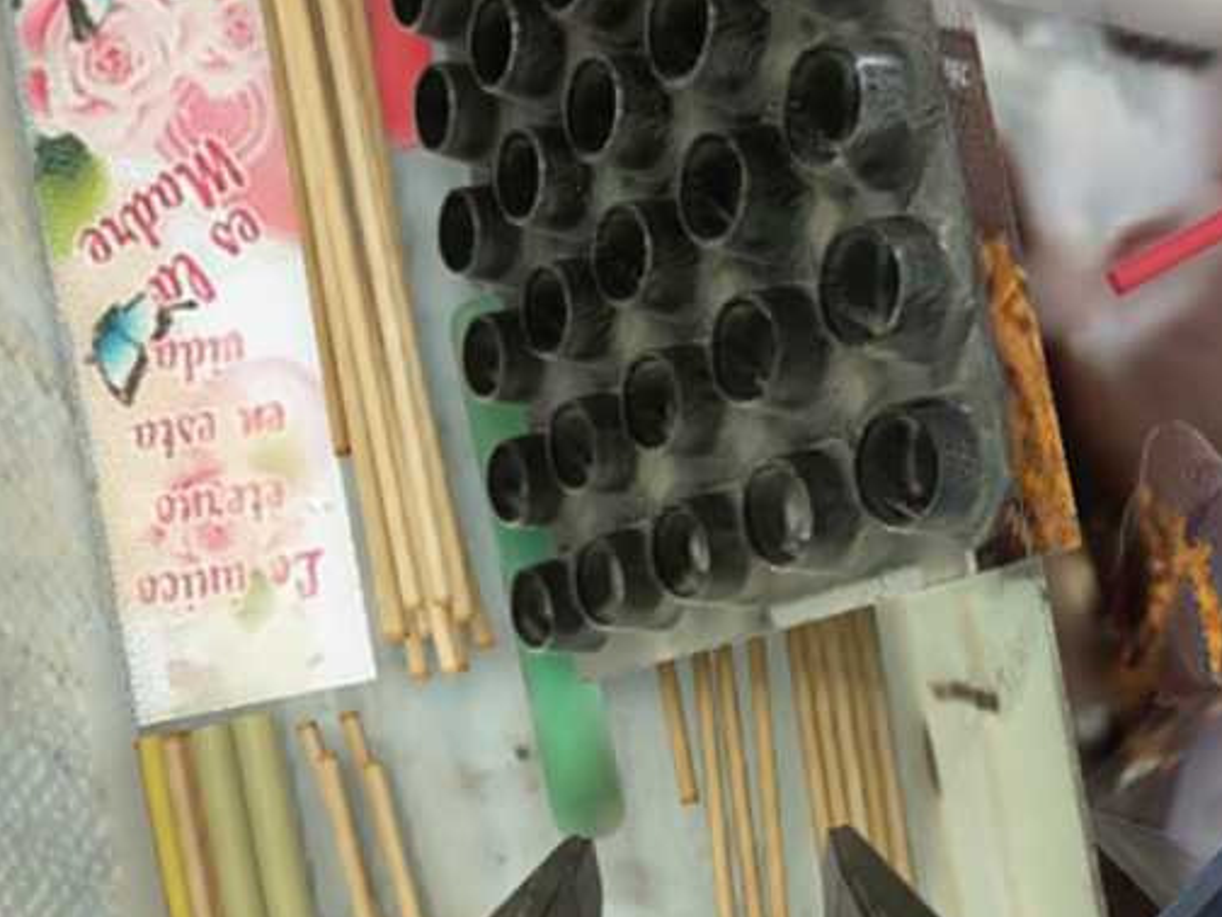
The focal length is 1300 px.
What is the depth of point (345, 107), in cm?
22.4
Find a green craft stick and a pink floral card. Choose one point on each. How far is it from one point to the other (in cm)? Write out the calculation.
Green craft stick: at (583, 809), depth ≈ 23.1 cm
Pink floral card: at (146, 258), depth ≈ 23.2 cm
Offset across the image ≈ 12.5 cm
Depth offset = 23.2 - 23.1 = 0.1 cm
Straight-line distance = √(offset across the image² + depth offset²) = √(12.5² + 0.1²) = 12.5 cm
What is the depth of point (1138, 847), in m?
0.180
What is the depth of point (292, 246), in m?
0.234
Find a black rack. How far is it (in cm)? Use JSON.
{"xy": [684, 319], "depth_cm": 19.3}
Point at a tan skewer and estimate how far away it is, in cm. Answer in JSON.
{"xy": [345, 86], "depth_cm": 22.4}
